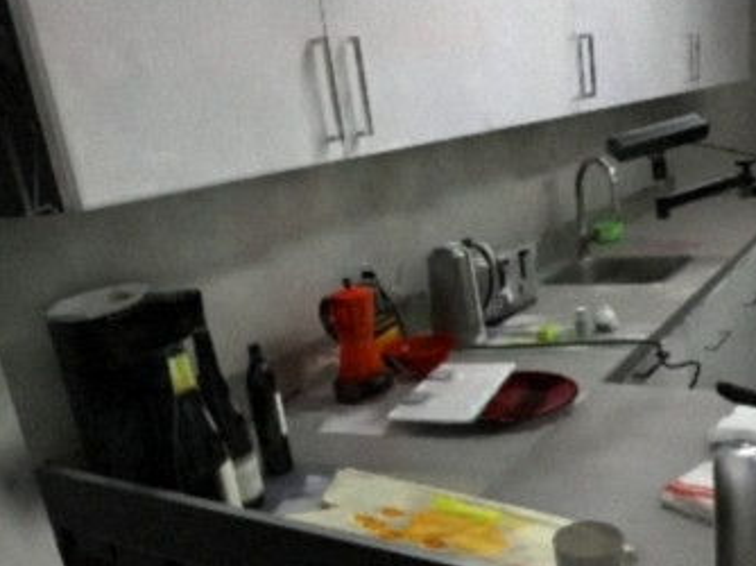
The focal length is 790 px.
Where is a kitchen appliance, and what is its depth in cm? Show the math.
Location: (447, 279)
Edges: (459, 240), (467, 348)
Apparent span = √((467 - 459)² + (348 - 240)²) = 108 px
Real span ≈ 25.7 cm
Depth = focal length × real span / apparent span = 790 × 25.7 / 108 = 188.0 cm
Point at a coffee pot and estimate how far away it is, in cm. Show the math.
Location: (345, 311)
Edges: (341, 289), (369, 404)
Apparent span = √((369 - 341)² + (404 - 289)²) = 118 px
Real span ≈ 24.1 cm
Depth = focal length × real span / apparent span = 790 × 24.1 / 118 = 161.3 cm
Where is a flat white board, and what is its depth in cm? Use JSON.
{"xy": [467, 383], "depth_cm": 157.9}
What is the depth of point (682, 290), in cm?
216.0
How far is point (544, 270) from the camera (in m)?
2.665
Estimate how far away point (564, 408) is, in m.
1.461
